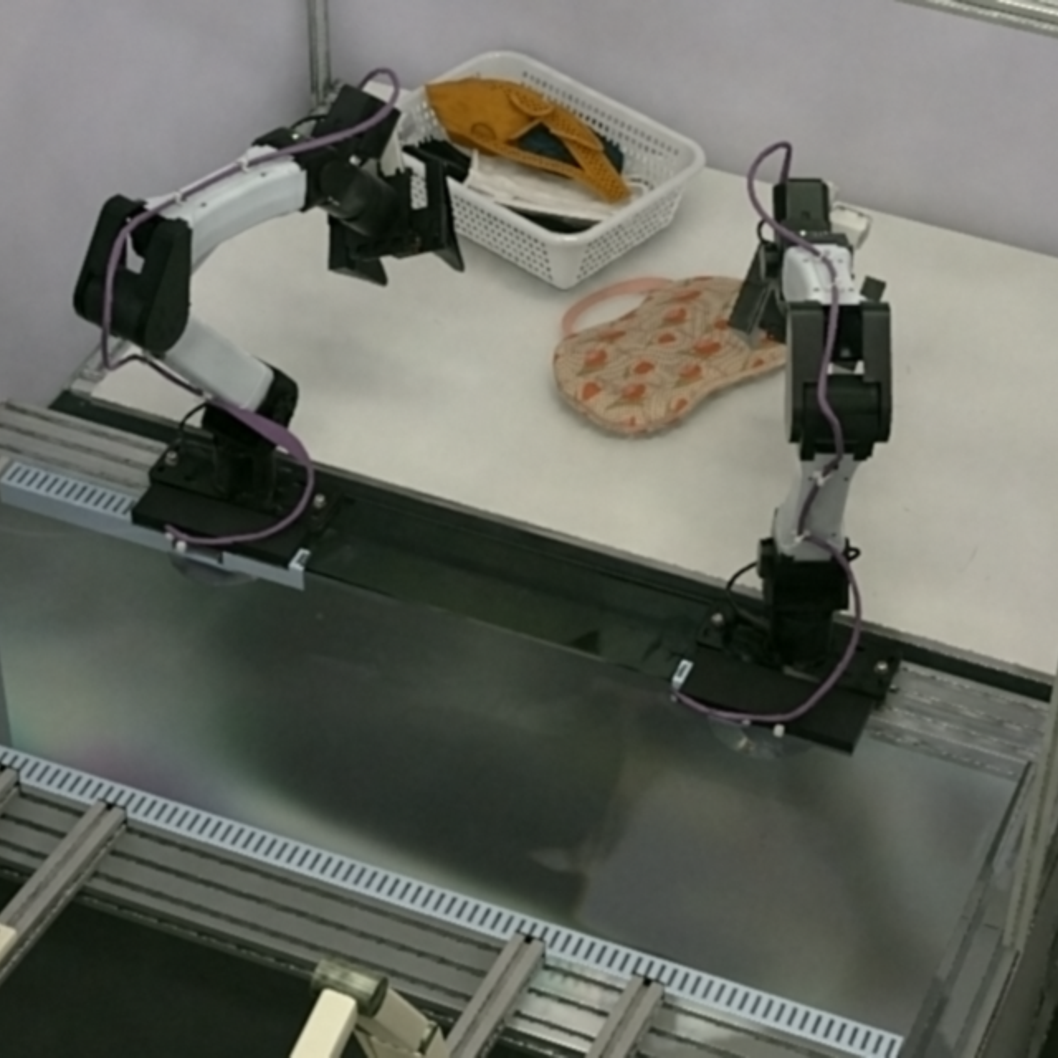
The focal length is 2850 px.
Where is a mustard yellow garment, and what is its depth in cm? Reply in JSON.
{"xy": [485, 111], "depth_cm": 335.5}
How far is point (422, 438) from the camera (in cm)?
307.7
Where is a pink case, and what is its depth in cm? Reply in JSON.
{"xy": [619, 366], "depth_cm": 311.3}
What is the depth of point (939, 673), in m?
2.85
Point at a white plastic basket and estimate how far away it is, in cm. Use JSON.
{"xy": [566, 263], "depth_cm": 323.7}
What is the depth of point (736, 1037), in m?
2.49
